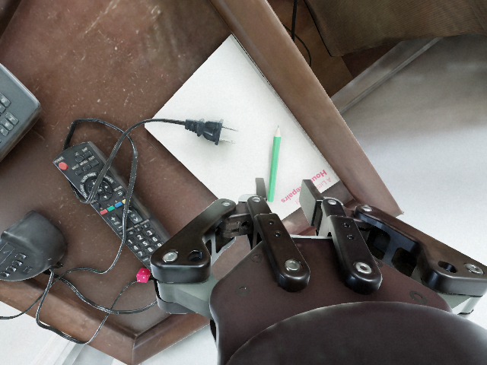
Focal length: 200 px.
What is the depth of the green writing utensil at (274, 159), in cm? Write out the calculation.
Actual span ≈ 8.7 cm
Opposite edges: (270, 202), (278, 125)
Span in pixels = √((278 - 270)² + (202 - 125)²) = 77 px
Distance from the camera = focal length × actual span / span in pixels = 200 × 8.7 / 77 = 22.6 cm
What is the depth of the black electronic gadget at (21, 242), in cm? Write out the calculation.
Actual span ≈ 7.3 cm
Opposite edges: (9, 226), (43, 271)
Span in pixels = √((43 - 9)² + (271 - 226)²) = 56 px
Distance from the camera = focal length × actual span / span in pixels = 200 × 7.3 / 56 = 26.1 cm
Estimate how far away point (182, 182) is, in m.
0.248
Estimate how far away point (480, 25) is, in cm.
31.0
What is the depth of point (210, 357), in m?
0.318
